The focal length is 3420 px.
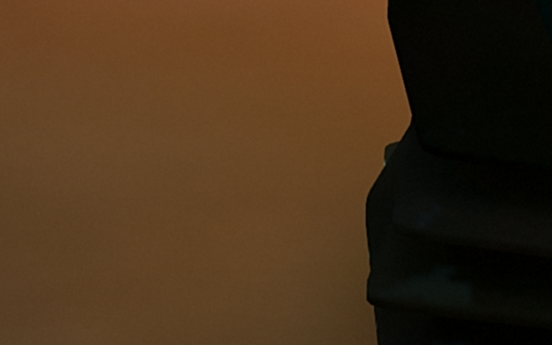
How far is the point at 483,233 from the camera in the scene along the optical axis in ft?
1.650

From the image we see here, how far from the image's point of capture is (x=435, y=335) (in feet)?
1.705

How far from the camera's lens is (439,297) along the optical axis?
50.8cm

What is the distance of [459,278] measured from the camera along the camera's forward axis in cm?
51.1

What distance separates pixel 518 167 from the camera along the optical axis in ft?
1.646

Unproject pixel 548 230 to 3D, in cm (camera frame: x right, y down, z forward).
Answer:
(4.0, 0.9, 50.2)

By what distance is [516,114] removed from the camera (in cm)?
50.9

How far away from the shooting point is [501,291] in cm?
50.9

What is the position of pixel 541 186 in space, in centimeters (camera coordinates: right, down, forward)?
(4.0, 0.2, 51.2)

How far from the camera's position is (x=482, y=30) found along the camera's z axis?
0.545 m

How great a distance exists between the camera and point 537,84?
51.9cm
